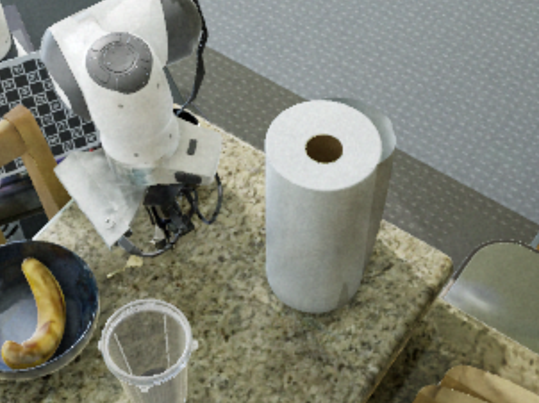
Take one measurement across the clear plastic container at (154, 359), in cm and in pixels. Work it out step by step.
Real size ≈ 9.2 cm
Edge pixels: (119, 380), (191, 333)
Size in the image = √((191 − 119)² + (380 − 333)²) = 86 px
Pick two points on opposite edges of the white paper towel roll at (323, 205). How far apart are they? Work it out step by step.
Real size ≈ 15.0 cm
Edge pixels: (265, 205), (385, 205)
Size in the image = 385 − 265 = 120 px
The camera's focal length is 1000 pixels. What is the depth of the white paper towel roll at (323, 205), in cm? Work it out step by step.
Depth = focal length × real size ÷ size in the image = 1000 × 15.0 ÷ 120 = 125.0 cm
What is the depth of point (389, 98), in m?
2.78
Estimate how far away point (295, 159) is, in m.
1.09
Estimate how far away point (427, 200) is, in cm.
259.2
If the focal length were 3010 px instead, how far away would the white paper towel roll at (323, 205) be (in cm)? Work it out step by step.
Depth = focal length × real size ÷ size in the image = 3010 × 15.0 ÷ 120 = 376.2 cm
